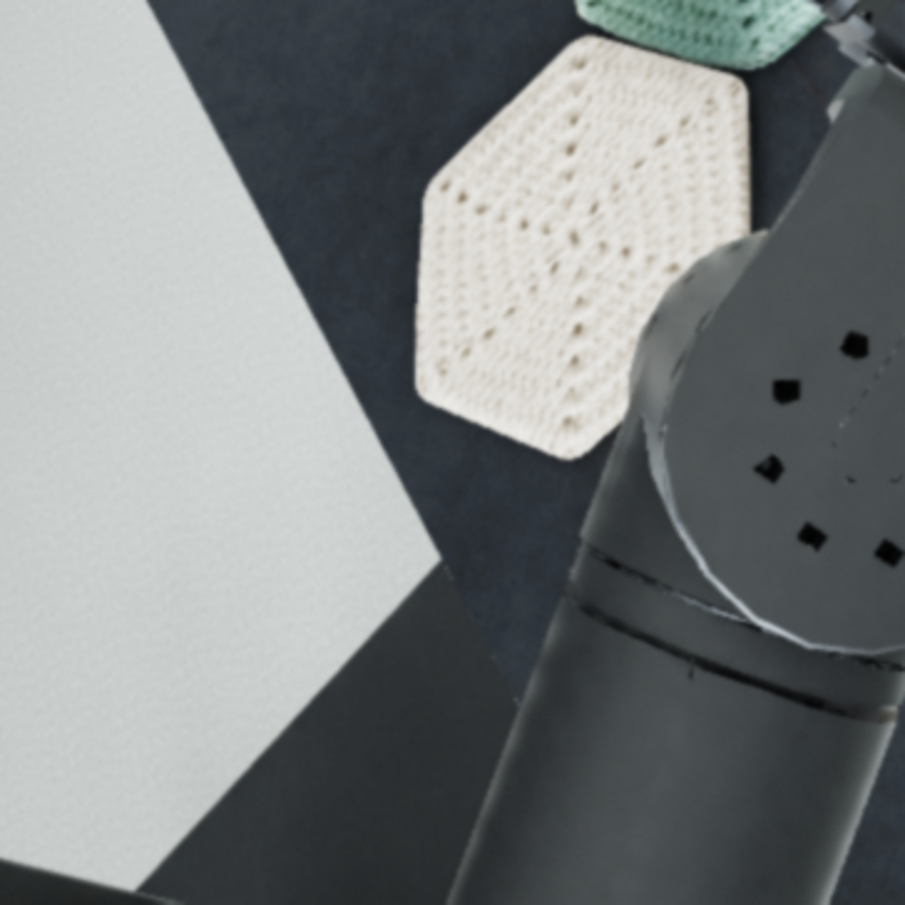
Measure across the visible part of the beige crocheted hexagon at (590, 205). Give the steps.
Physical span ≈ 15.7 cm
Edge pixels: (450, 410), (690, 62)
Span in the image = sqrt((690 - 450)^2 + (410 - 62)^2) = 423 px
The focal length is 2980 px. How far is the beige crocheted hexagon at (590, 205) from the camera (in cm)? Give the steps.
Distance from the camera = focal length * physical span / span in the image = 2980 * 15.7 / 423 = 110.6 cm
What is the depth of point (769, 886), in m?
0.593
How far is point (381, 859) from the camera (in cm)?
161.7
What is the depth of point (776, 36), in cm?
107.8
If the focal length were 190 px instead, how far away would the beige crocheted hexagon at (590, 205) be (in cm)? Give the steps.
Distance from the camera = focal length * physical span / span in the image = 190 * 15.7 / 423 = 7.1 cm
